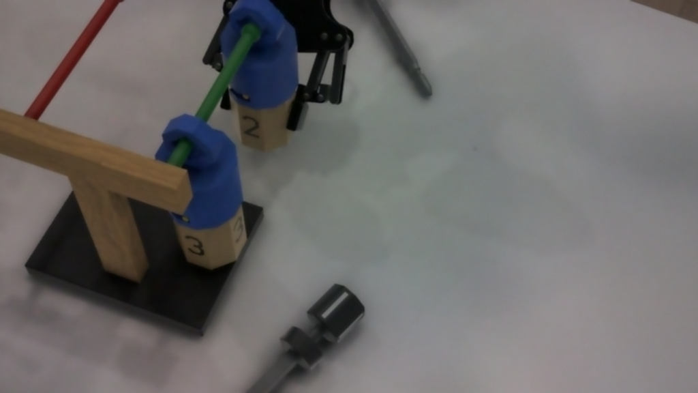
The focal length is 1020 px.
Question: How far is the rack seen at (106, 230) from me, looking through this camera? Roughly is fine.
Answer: Roughly 62 centimeters.

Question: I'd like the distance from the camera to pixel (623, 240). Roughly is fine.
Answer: Roughly 71 centimeters.

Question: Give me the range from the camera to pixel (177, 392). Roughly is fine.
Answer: Roughly 64 centimeters.

